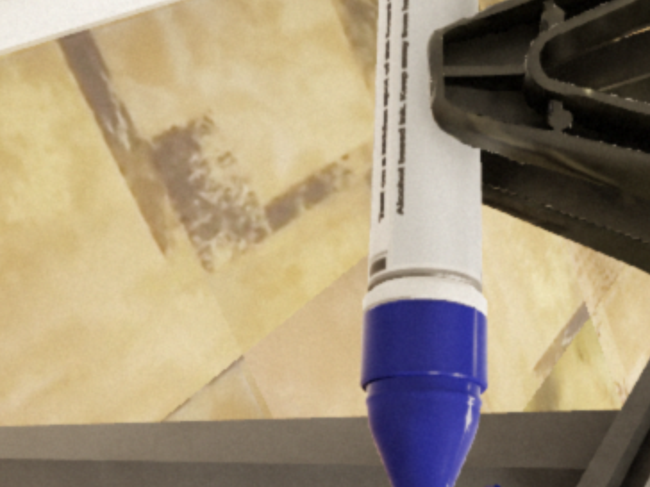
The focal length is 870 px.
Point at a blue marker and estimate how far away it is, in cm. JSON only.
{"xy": [438, 250], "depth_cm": 10.5}
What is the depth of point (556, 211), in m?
0.12
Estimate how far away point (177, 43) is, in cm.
124.4
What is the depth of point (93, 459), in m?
0.60
